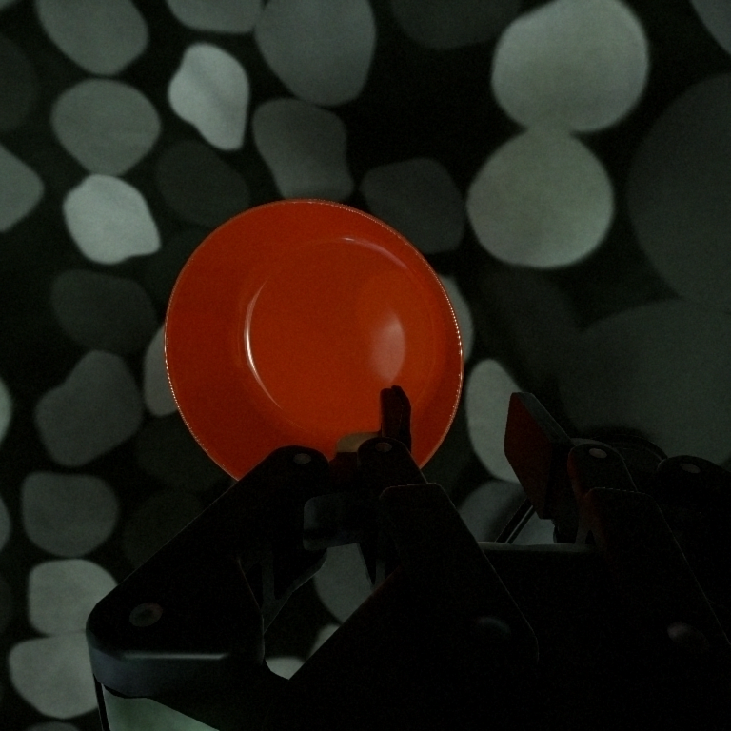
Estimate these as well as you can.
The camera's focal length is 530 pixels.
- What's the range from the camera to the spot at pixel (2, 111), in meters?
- approx. 0.211 m
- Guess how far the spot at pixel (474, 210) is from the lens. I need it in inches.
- approx. 8.6 in
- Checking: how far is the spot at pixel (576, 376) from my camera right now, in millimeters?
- approx. 223 mm
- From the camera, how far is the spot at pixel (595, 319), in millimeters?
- approx. 215 mm
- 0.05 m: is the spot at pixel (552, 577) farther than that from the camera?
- yes
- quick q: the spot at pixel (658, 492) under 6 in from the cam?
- yes
